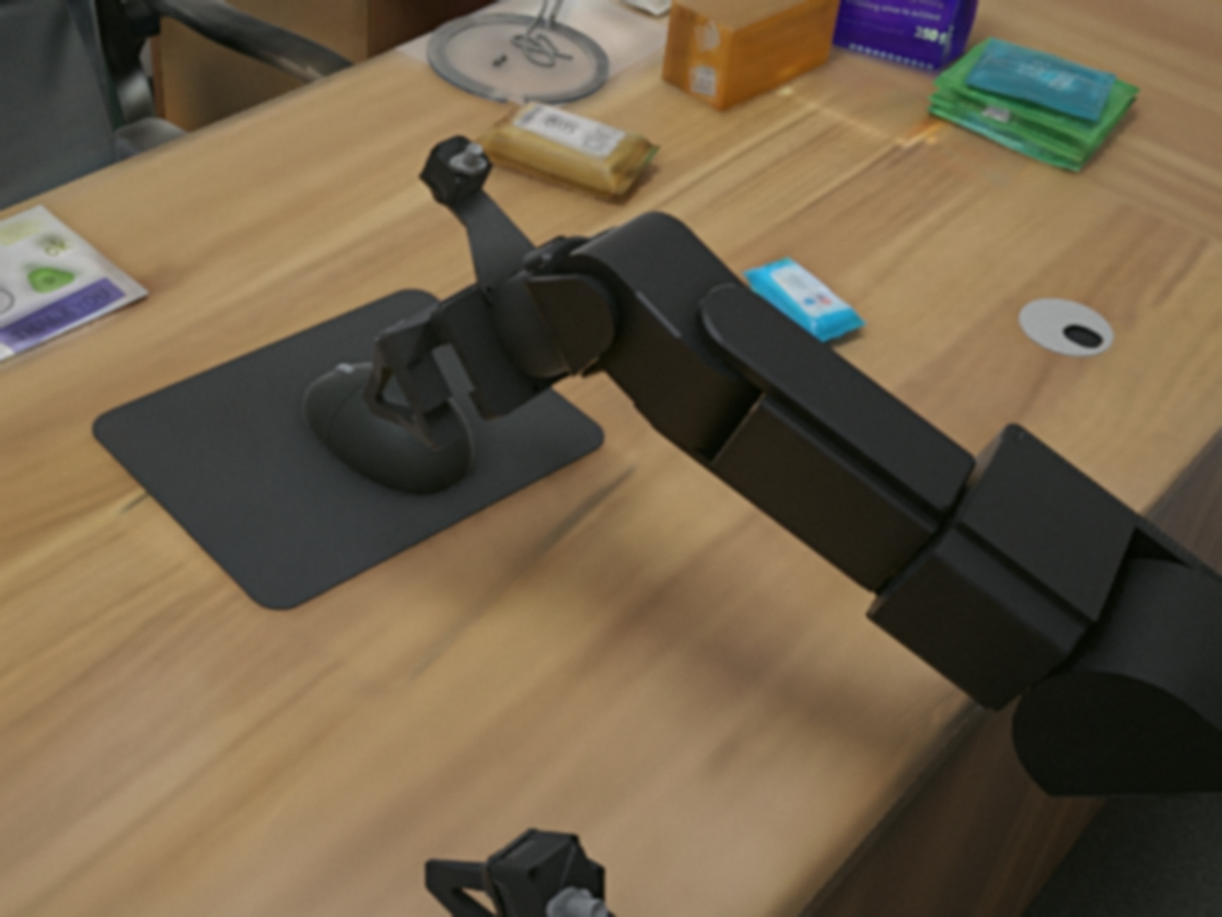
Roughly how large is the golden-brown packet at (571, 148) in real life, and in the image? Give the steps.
Actual size ≈ 12.0 cm
Endpoints: (493, 124), (640, 171)
Apparent size = √((640 − 493)² + (171 − 124)²) = 154 px
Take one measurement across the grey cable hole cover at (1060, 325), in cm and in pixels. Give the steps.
Actual size ≈ 6.9 cm
Endpoints: (1019, 312), (1112, 343)
Apparent size = √((1112 − 1019)² + (343 − 312)²) = 98 px
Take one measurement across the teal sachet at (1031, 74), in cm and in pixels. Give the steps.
Actual size ≈ 11.5 cm
Endpoints: (978, 59), (1107, 97)
Apparent size = √((1107 − 978)² + (97 − 59)²) = 134 px
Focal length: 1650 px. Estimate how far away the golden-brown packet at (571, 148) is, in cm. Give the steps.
Distance = focal length × actual size ÷ apparent size = 1650 × 12.0 ÷ 154 = 128.6 cm
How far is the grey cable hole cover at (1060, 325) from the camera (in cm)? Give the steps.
Distance = focal length × actual size ÷ apparent size = 1650 × 6.9 ÷ 98 = 116.2 cm
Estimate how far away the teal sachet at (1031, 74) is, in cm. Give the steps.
Distance = focal length × actual size ÷ apparent size = 1650 × 11.5 ÷ 134 = 141.6 cm
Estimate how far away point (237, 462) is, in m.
1.001
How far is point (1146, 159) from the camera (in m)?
1.409
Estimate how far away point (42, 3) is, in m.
1.543
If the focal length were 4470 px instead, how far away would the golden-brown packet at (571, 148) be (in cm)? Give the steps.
Distance = focal length × actual size ÷ apparent size = 4470 × 12.0 ÷ 154 = 348.3 cm
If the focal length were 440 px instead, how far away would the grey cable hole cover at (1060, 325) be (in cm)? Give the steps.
Distance = focal length × actual size ÷ apparent size = 440 × 6.9 ÷ 98 = 31.0 cm
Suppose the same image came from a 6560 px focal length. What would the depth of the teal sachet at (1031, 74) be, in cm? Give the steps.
Distance = focal length × actual size ÷ apparent size = 6560 × 11.5 ÷ 134 = 563.0 cm
